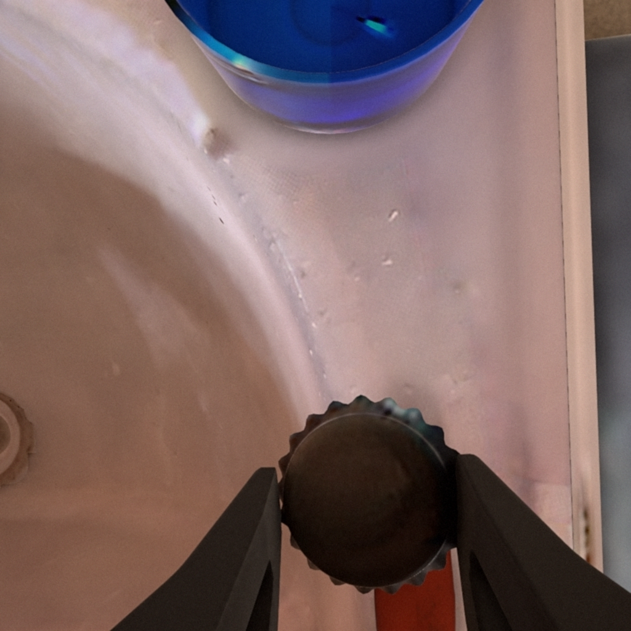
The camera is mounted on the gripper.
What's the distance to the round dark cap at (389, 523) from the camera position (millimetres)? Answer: About 107 mm
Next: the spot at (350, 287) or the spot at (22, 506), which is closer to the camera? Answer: The spot at (350, 287)
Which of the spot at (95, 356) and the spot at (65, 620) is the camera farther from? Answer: The spot at (95, 356)
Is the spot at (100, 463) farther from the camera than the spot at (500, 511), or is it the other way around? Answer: The spot at (100, 463)
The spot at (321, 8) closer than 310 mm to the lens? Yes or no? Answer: Yes
